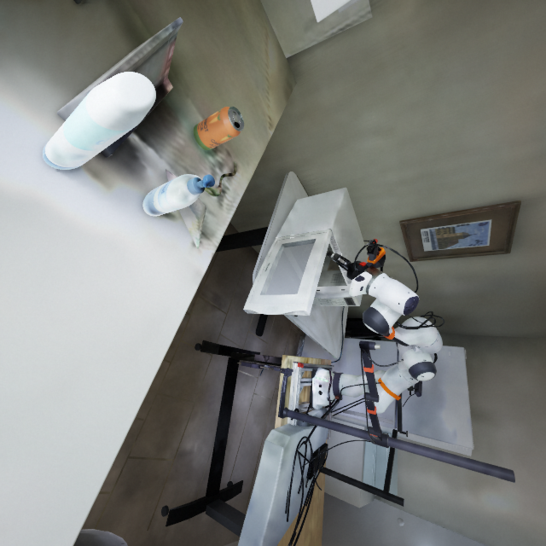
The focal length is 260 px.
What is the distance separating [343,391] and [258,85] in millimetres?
1446

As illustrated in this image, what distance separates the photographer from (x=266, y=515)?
3.197ft

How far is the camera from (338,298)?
141.3 centimetres

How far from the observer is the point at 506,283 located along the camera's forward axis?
1.957m

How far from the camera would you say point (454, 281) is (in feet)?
6.826

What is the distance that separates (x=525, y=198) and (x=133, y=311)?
1.853m

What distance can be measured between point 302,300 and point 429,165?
3.346 ft

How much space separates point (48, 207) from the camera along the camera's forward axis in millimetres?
407

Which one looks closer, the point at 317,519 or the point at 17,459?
the point at 17,459

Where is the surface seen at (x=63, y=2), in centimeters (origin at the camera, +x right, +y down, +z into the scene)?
(-36.2, -46.7, 44.2)

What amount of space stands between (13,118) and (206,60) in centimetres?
52.7

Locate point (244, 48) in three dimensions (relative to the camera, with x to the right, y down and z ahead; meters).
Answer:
(-0.096, -0.754, 0.858)

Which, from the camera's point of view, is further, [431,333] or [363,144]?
[363,144]

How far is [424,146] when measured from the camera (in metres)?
1.231

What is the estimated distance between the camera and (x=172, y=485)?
156.4 cm

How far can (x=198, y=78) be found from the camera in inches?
26.85

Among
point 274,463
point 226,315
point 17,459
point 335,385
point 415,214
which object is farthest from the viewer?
point 226,315
